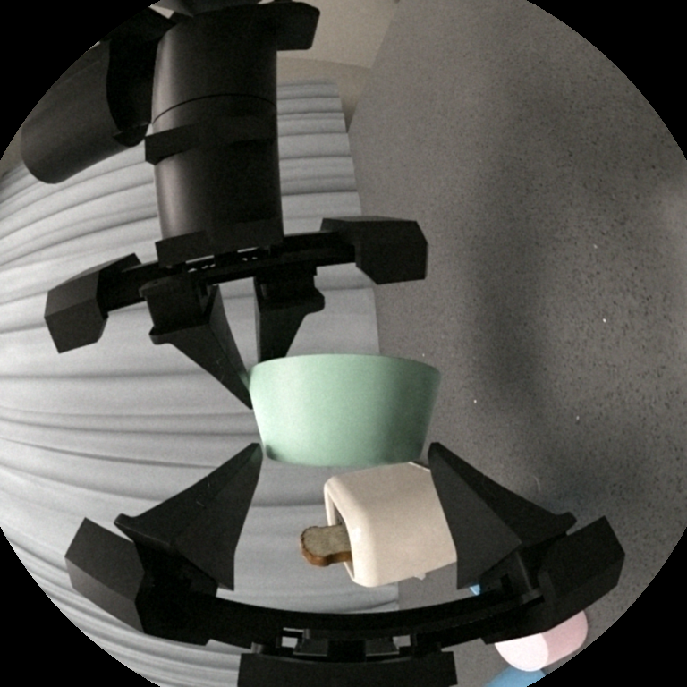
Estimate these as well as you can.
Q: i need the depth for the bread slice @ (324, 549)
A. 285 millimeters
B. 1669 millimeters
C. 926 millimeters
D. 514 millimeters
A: A. 285 millimeters
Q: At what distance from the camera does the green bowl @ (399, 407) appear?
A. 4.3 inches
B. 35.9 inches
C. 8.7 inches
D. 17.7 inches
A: A. 4.3 inches
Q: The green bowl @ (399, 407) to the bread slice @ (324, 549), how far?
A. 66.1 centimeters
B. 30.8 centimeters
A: B. 30.8 centimeters
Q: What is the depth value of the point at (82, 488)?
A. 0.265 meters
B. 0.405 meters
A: B. 0.405 meters
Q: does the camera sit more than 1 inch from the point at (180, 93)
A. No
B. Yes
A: B. Yes
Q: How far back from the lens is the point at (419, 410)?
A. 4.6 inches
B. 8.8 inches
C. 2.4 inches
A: A. 4.6 inches
